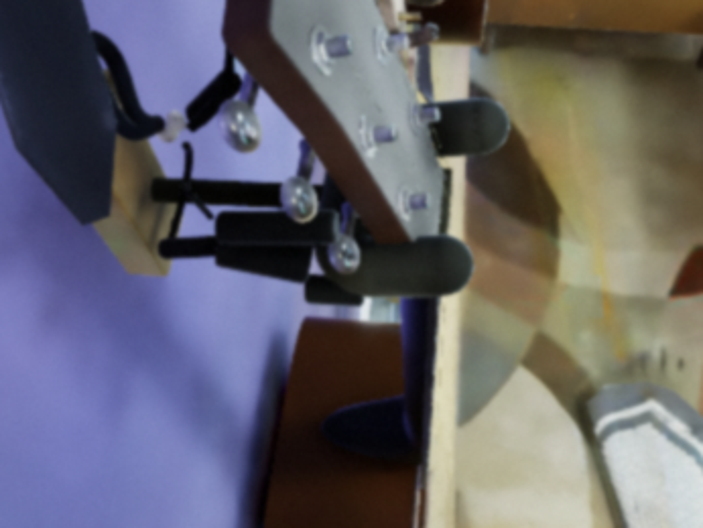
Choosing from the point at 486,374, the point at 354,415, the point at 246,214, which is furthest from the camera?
the point at 486,374

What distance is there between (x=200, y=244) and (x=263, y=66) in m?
0.091

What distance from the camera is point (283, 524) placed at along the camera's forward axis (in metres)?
0.599

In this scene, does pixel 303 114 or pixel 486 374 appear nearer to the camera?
pixel 303 114

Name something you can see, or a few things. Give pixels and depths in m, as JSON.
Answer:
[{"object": "acoustic guitar", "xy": [391, 179], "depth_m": 0.251}]

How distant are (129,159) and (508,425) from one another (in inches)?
57.75

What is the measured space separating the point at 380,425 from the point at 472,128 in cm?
35.1

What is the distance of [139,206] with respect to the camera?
0.305 metres

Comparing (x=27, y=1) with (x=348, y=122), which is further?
(x=348, y=122)

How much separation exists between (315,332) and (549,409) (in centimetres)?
111.0

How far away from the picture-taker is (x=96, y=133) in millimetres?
177

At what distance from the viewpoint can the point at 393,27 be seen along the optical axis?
708 mm

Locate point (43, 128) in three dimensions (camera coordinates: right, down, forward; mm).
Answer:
(-70, -31, 169)

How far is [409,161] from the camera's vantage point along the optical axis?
0.271 metres

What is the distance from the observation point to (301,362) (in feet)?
2.176

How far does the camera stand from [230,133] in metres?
0.197

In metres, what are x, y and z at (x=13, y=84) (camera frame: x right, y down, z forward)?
(-0.074, -0.039, 0.164)

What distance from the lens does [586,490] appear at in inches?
60.46
